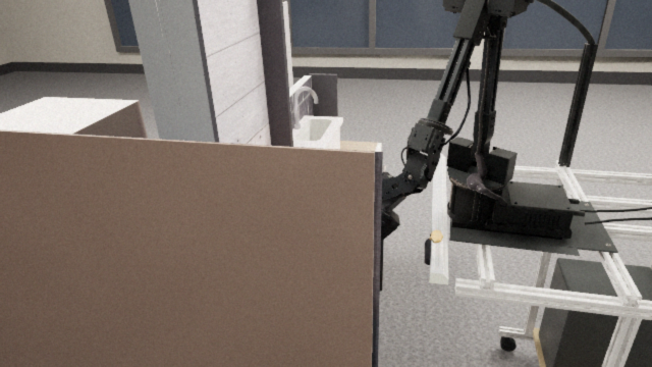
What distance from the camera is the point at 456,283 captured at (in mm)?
691

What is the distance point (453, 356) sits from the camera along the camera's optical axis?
4.198ft

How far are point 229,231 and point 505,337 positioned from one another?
0.991 m

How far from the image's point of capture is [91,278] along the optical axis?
2.328 feet

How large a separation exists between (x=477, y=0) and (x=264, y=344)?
57.4 cm

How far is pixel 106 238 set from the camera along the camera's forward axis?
2.161ft

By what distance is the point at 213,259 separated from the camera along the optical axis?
2.062 feet

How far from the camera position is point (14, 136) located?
0.609m

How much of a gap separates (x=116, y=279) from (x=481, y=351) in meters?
1.033

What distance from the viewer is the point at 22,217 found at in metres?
0.681

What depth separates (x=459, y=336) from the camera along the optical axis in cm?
134.2

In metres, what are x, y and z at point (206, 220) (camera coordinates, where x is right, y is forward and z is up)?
(-0.160, 0.599, -0.050)

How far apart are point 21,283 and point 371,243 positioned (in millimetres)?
614

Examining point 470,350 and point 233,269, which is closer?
point 233,269

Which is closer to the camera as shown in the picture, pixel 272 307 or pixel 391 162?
pixel 272 307

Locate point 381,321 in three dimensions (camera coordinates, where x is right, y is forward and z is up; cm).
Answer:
(17.5, 140.9, -43.5)

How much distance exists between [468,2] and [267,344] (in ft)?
1.855

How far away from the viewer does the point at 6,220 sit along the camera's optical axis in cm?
69.3

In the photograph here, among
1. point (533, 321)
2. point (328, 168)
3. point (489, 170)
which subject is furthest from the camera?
point (533, 321)

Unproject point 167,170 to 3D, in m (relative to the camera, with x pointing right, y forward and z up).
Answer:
(-0.204, 0.576, 0.016)

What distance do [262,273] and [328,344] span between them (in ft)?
0.481

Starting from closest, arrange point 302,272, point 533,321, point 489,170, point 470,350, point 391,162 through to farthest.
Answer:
point 302,272
point 489,170
point 533,321
point 470,350
point 391,162

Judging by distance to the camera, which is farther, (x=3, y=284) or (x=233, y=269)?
(x=3, y=284)
